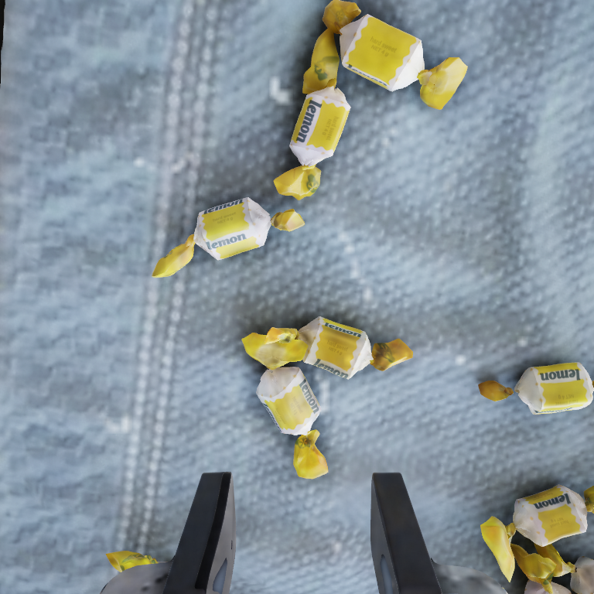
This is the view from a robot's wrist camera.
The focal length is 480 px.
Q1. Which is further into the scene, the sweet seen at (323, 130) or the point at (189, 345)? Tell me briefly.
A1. The point at (189, 345) is deeper.

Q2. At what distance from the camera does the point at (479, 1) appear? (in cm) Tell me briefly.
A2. Around 14.9 centimetres.

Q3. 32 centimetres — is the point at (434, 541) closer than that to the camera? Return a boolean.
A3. true

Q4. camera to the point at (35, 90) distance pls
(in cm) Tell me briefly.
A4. The camera is 15.2 centimetres from the point at (35, 90).

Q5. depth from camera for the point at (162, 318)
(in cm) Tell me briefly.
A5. Somewhere near 17.2 centimetres.

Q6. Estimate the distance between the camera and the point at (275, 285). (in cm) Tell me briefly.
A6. Depth: 16.8 centimetres.

